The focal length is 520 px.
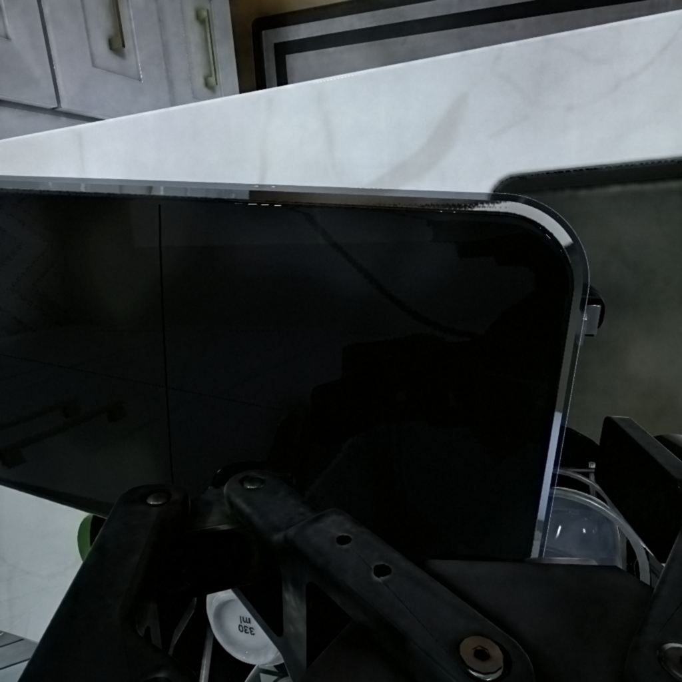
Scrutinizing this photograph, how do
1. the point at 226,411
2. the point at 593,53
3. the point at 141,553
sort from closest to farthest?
1. the point at 141,553
2. the point at 226,411
3. the point at 593,53

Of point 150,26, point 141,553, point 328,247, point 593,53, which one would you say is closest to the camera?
point 141,553

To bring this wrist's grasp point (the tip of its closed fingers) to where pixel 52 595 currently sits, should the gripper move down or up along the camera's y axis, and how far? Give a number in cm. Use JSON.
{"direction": "down", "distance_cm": 30.6}

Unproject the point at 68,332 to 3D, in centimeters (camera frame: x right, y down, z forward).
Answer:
(-10.0, -0.3, 19.0)

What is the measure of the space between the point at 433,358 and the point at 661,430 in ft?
1.863

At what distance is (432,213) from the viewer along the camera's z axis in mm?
135

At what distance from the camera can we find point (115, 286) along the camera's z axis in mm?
177

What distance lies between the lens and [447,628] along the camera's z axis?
0.069 metres

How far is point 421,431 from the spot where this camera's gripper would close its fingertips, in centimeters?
2.0

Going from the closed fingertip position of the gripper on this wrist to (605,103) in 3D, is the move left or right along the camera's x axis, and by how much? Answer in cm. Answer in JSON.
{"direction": "right", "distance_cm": 13.6}

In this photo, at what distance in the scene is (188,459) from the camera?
184 millimetres

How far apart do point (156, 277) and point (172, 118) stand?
0.336 meters

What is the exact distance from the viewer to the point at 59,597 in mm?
673

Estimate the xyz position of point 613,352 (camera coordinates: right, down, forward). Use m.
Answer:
(0.307, 0.013, 0.585)

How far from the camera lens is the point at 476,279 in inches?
5.26

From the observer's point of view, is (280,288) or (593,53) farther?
(593,53)

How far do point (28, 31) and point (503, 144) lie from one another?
0.739m

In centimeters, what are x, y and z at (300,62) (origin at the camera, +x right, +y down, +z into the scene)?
(-10.3, -70.1, 130.9)

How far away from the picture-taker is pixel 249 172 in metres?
0.433

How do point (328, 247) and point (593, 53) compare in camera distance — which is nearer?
point (328, 247)

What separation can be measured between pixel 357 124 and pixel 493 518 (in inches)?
12.81

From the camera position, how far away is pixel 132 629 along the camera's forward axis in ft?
0.240

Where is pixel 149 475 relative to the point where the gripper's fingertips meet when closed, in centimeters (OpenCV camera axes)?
(-10.4, 2.3, 2.6)

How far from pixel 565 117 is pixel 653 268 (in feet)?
0.944

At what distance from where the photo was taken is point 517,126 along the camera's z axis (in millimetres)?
353

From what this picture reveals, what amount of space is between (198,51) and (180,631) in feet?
4.098

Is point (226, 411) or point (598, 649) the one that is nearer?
point (598, 649)
